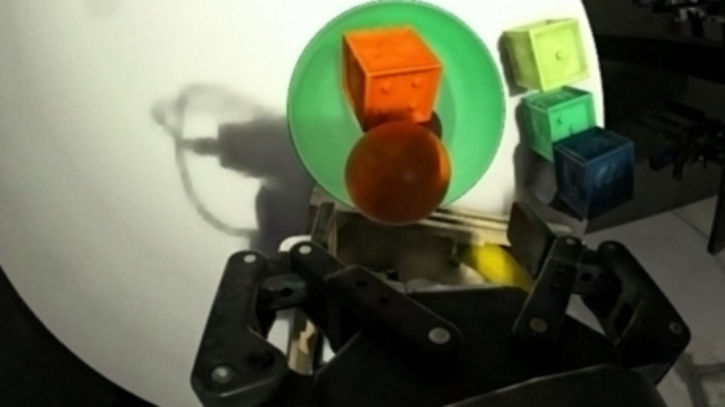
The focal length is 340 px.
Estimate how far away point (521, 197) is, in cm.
34.1
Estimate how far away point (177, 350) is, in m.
0.443
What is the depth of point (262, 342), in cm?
7.5
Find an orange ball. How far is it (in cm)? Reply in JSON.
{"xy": [383, 185], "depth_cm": 20.1}
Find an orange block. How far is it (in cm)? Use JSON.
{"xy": [406, 69], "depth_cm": 20.4}
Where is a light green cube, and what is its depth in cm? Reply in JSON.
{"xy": [545, 41], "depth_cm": 23.1}
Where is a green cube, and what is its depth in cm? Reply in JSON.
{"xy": [544, 116], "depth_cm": 26.7}
